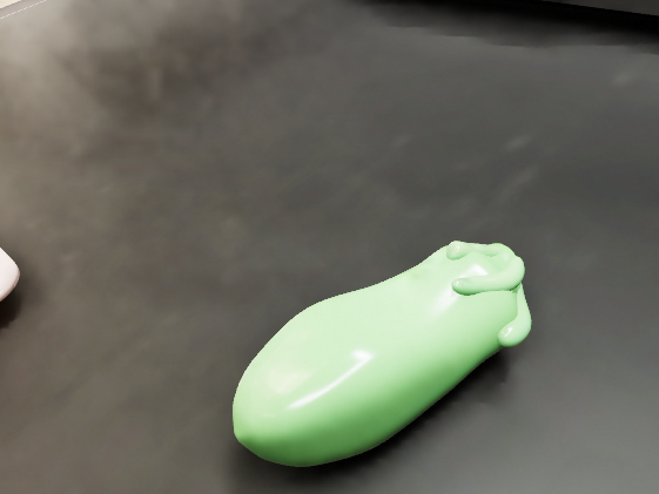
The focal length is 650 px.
**Measure how far the surface at (x=120, y=439) and the green toy vegetable located at (x=401, y=330) are from each other. Measure in mm. Digits only.**
77

**Measure how far the surface at (x=376, y=170) and the surface at (x=329, y=95) are from each other. Measure in mm. Digits only.**
67

**Measure how far the surface at (x=600, y=345) and the surface at (x=358, y=293) are from each other. Measure in mm. Digits only.**
65

**Measure how far the surface at (x=522, y=350) and the surface at (x=249, y=128) are from each other. Measure in mm. Digits only.**
157

**At what distance from the camera does the green toy vegetable located at (x=401, y=330) appear? Measure in mm. Digits only.**
140

**Depth-wise, the surface at (x=358, y=293) or the surface at (x=329, y=95): which comes first?**
surface at (x=358, y=293)

**What depth does the camera see the surface at (x=522, y=350) at? Measure in mm. Digits only.**
168

**Looking at this photo, what's the depth of the surface at (x=376, y=170)? Measure in mm. Digits only.**
240

